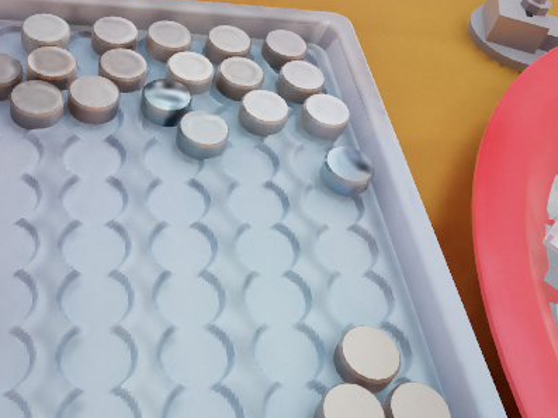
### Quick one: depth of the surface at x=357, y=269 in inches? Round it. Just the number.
6

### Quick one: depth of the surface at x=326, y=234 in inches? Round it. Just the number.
6

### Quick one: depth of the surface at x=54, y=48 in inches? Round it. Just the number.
6

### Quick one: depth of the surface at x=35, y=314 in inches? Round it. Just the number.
5

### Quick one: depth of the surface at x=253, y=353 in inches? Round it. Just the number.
5

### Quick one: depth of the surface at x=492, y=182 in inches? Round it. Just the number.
6

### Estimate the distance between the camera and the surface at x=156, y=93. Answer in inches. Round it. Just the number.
6

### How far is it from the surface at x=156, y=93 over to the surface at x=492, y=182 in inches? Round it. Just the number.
3

